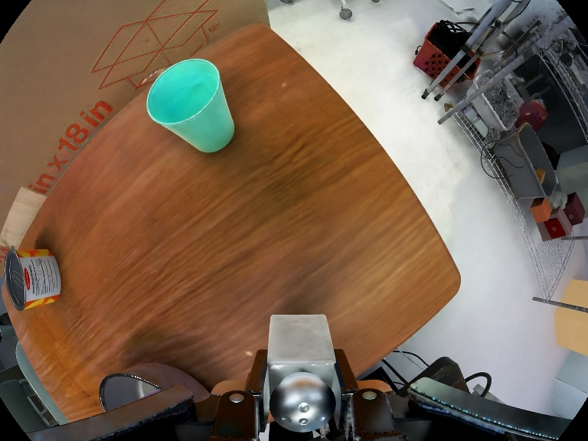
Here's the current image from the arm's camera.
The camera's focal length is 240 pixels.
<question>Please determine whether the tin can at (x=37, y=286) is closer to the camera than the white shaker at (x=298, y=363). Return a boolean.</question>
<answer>false</answer>
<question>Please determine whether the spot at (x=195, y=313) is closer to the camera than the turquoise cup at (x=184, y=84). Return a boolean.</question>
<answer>false</answer>
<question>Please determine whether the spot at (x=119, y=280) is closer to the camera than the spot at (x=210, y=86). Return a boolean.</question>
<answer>false</answer>
